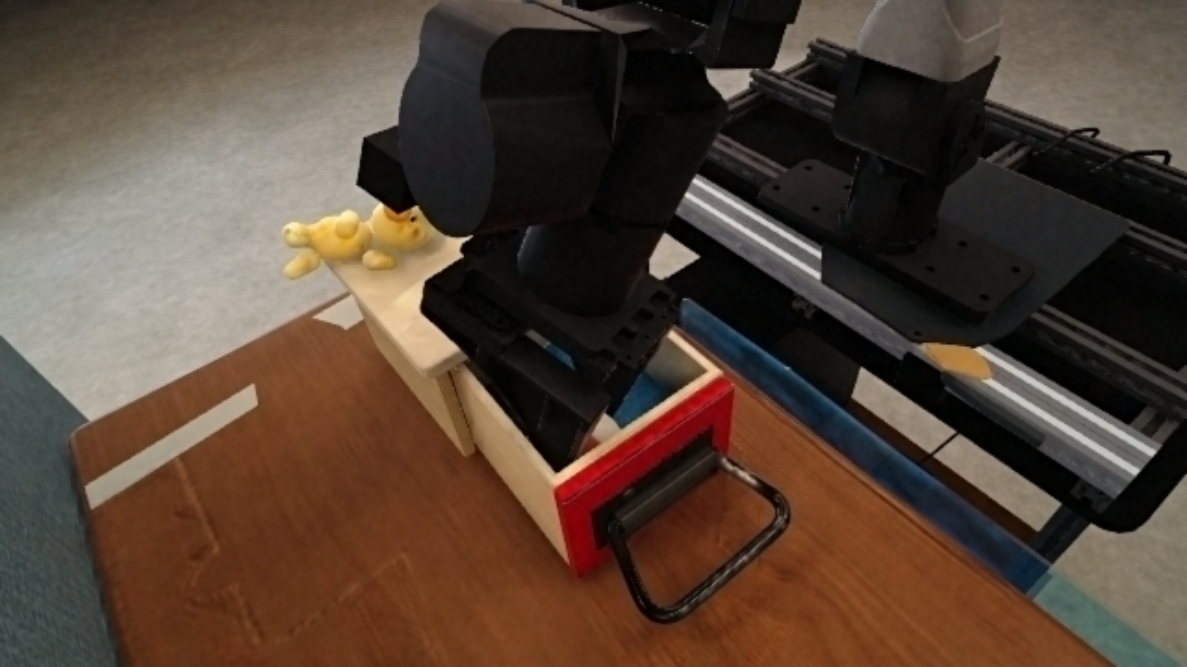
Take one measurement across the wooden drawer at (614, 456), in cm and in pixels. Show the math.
Actual size ≈ 13.4 cm
Edge pixels: (534, 518), (723, 374)
Size in the image = √((723 − 534)² + (518 − 374)²) = 238 px
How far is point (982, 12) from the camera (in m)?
0.375
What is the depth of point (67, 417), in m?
0.547
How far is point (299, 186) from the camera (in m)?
1.908
